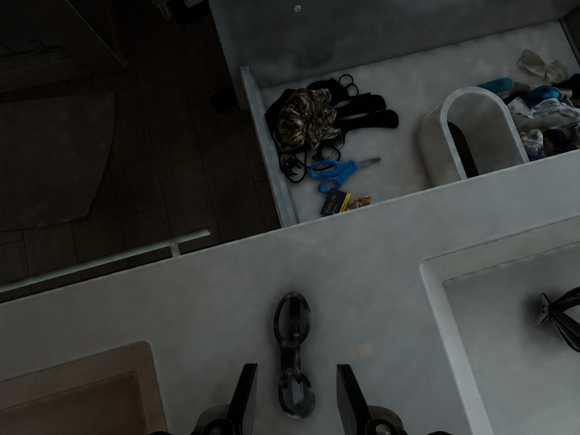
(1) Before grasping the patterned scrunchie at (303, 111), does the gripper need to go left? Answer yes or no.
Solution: No
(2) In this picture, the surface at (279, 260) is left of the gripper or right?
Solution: Left
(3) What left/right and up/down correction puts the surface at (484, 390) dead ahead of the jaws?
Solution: 226 mm to the right and 120 mm down
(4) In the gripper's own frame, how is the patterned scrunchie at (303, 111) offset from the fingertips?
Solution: 18 mm to the right, 255 mm up and 275 mm forward
